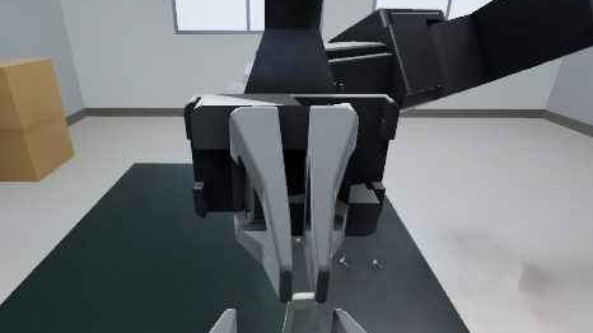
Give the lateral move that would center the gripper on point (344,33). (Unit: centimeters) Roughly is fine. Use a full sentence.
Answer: To line the gripper up with point (344,33), it needs to move 8 cm right.
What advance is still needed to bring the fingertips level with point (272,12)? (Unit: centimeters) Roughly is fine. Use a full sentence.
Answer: The fingertips would draw level with point (272,12) after a forward move of 9 cm.
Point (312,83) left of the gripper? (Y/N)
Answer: N
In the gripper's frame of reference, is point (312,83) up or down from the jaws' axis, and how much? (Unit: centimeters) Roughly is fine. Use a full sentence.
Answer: The up/down move of the end effector in its own frame that lines it up with point (312,83) is 7 cm up.
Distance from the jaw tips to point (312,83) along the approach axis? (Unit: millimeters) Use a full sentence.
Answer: The gripper's remaining advance to be level with point (312,83) is 91 mm.
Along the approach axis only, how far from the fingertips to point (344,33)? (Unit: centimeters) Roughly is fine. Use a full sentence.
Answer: Depth-wise, along the approach, point (344,33) lies in front of the fingers by 35 cm.
